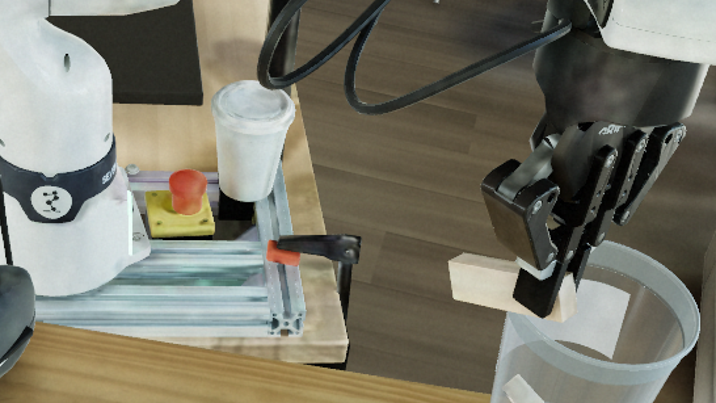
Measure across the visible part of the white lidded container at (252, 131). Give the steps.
Physical size ≈ 7.6 cm
Edges: (216, 131), (281, 151)
Apparent size = √((281 - 216)² + (151 - 131)²) = 68 px
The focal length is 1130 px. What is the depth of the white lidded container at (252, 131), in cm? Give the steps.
Distance = focal length × physical size / apparent size = 1130 × 7.6 / 68 = 126.3 cm
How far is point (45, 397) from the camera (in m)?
0.741
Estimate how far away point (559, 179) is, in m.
0.516
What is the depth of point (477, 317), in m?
2.270
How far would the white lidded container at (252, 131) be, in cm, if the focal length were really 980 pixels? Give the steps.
Distance = focal length × physical size / apparent size = 980 × 7.6 / 68 = 109.5 cm
